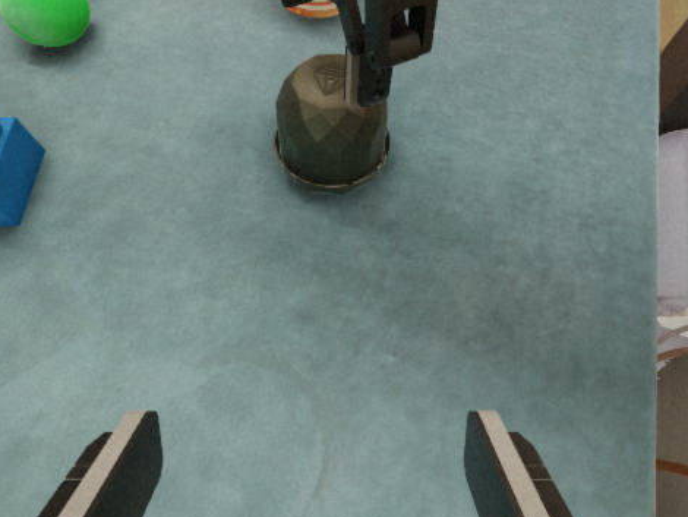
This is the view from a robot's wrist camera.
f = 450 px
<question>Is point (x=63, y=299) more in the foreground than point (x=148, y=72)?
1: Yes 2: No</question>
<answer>1</answer>
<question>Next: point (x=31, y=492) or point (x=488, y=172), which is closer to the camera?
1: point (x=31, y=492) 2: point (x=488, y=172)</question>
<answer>1</answer>
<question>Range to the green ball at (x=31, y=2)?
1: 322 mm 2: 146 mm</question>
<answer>1</answer>
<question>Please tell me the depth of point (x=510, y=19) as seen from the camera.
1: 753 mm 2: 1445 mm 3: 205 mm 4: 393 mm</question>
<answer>4</answer>
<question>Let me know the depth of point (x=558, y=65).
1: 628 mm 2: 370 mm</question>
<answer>2</answer>
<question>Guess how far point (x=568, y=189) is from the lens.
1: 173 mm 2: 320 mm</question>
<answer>2</answer>
